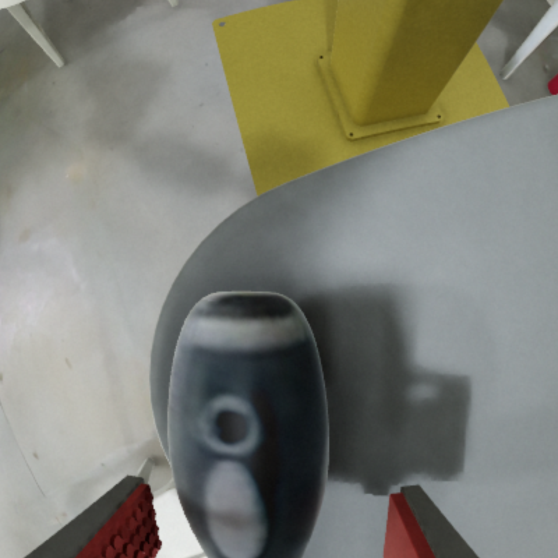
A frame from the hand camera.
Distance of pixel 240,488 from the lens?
about 65 millimetres
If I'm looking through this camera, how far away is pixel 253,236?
about 106 millimetres
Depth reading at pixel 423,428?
about 101 millimetres
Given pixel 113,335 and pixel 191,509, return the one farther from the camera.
pixel 113,335
